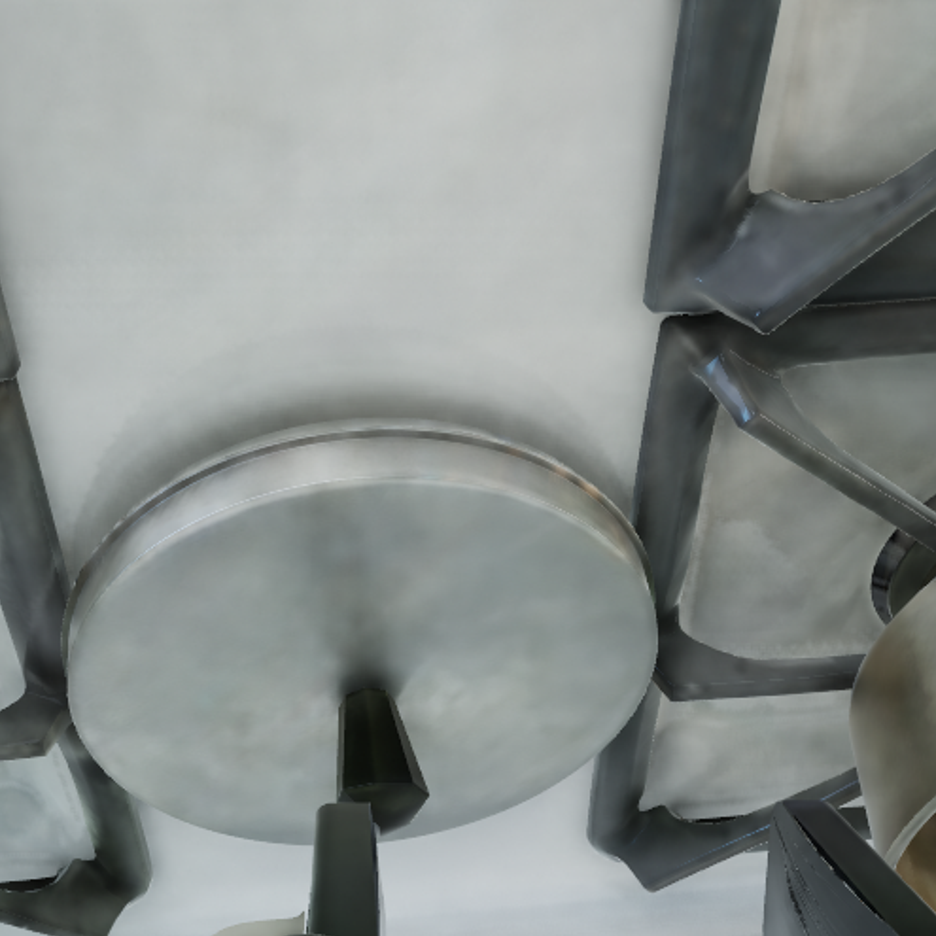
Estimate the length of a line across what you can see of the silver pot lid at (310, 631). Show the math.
Actual span ~ 14.8 cm
Edges: (60, 638), (658, 622)
Span in pixels = sqrt((658 - 60)**2 + (638 - 622)**2) = 598 px
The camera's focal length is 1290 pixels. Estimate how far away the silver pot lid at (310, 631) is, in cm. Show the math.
Depth = focal length * actual span / span in pixels = 1290 * 14.8 / 598 = 31.9 cm
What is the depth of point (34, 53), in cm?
24.2
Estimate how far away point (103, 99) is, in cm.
24.9
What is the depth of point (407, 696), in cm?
33.4
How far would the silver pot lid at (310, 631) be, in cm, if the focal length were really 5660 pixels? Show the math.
Depth = focal length * actual span / span in pixels = 5660 * 14.8 / 598 = 140.1 cm
